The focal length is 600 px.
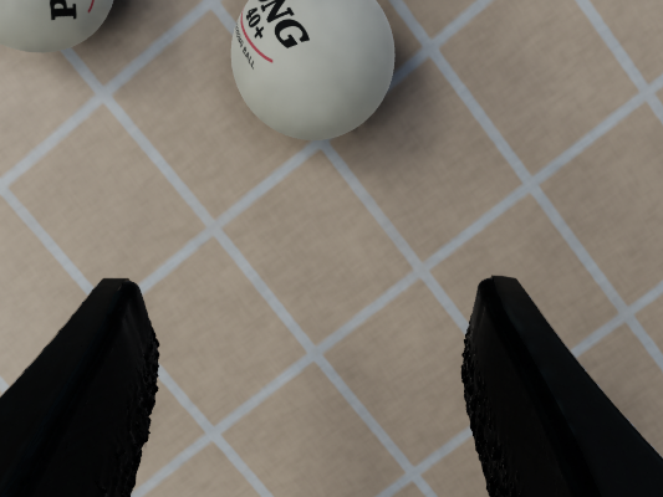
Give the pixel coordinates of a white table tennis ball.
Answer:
[312, 50]

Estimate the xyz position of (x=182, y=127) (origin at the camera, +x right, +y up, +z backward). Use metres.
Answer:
(-0.042, 0.034, -0.170)

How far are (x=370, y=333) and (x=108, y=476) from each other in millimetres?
101

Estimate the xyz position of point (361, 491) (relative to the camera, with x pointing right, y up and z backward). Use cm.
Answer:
(0.9, -7.5, -18.4)

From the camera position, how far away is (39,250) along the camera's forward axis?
174 millimetres

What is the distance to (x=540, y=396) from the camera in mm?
77

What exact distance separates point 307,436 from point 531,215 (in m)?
0.093

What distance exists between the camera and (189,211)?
17.3cm

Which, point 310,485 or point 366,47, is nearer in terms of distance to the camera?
point 366,47

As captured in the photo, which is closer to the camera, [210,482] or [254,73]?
[254,73]

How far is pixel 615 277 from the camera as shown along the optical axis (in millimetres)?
176

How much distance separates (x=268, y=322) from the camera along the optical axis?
177 millimetres

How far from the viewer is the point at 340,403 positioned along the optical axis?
18.1cm

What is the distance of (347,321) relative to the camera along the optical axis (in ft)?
0.582

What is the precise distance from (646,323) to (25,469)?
16.9 centimetres

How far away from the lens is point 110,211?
173 mm

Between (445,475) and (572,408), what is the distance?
0.120 m

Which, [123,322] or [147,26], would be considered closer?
[123,322]
